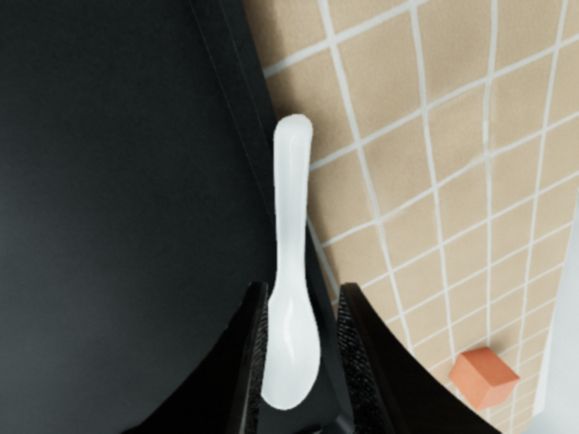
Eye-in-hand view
Quick check: fingertips to the white spoon at (x=291, y=178), along the approach axis, how far?
[1] 2.8 centimetres
[2] 1.3 centimetres
1
Which would be closer to the fingertips, the surface at (x=508, y=28) or the orange cube at (x=494, y=387)?
[1] the surface at (x=508, y=28)
[2] the orange cube at (x=494, y=387)
1
Given the gripper's current pointing direction, how far ahead of the fingertips is the surface at (x=576, y=217)?
[1] 19.3 centimetres
[2] 12.3 centimetres
2
